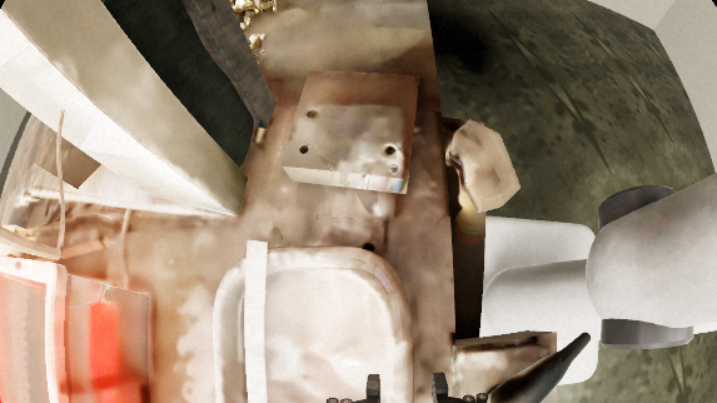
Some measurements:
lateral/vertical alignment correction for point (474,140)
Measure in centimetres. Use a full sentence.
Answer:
For a straight-on approach to point (474,140), shift the end effector 8.3 cm right and 17.1 cm up.
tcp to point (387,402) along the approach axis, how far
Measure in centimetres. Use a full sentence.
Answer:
To be level with point (387,402), the gripper must still advance 2.4 cm.
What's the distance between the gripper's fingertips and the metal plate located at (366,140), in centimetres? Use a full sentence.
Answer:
The gap from the gripper tips to the metal plate located at (366,140) is around 19.8 cm.
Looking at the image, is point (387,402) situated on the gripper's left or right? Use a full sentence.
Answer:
With the gripper as reference, point (387,402) sits to the left.
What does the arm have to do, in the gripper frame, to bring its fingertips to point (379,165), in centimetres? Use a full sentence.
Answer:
Measured from the fingertips in the gripper's own frame, point (379,165) lies 1.9 cm left, 13.9 cm up and 9.9 cm forward.
